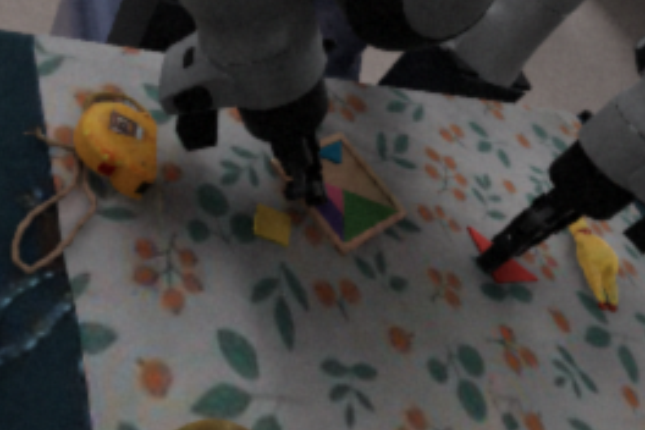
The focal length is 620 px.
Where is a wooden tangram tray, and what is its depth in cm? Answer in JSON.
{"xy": [367, 184], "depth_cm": 67.7}
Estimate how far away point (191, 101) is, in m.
0.466
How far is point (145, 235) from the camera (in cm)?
50.9
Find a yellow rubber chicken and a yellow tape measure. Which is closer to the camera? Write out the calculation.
Yellow rubber chicken: pixel (597, 267), depth: about 74.9 cm
Yellow tape measure: pixel (120, 155), depth: about 50.1 cm
Depths: 50.1 < 74.9
Closer: yellow tape measure
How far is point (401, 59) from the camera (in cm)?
109.2
